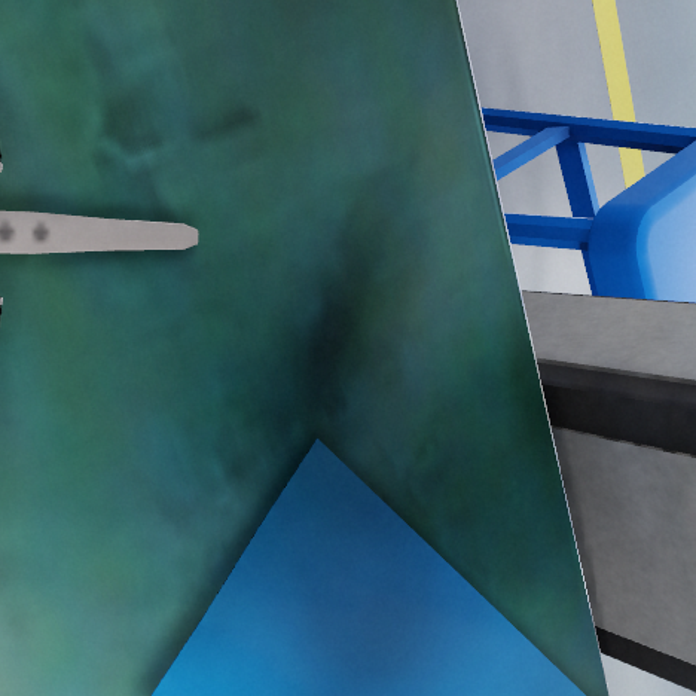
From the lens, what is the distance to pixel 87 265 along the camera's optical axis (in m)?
0.226

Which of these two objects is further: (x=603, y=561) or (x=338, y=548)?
(x=603, y=561)

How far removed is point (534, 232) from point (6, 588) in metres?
0.771

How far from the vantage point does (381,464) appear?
29.2 centimetres

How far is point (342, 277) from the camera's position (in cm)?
27.5

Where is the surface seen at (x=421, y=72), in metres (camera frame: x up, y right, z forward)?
(0.082, 0.022, 0.286)

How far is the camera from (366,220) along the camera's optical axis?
278mm

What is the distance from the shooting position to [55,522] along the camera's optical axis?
0.227m

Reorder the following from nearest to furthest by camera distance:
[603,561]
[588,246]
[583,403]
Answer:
[583,403]
[603,561]
[588,246]

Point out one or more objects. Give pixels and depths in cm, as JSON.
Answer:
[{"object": "stool", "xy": [632, 246], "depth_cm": 85.2}, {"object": "blue rectangular sheet", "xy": [345, 607], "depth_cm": 28.4}]

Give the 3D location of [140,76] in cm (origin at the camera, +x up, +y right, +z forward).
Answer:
(6.5, -5.0, 22.9)

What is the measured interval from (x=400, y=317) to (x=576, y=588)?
13.9cm

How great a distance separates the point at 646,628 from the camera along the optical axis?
41.8 centimetres

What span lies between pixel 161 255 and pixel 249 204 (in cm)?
2.9

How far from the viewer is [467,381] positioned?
1.023ft

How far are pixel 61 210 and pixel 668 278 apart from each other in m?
0.755

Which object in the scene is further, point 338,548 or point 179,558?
point 338,548

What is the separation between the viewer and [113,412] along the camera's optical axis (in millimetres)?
234
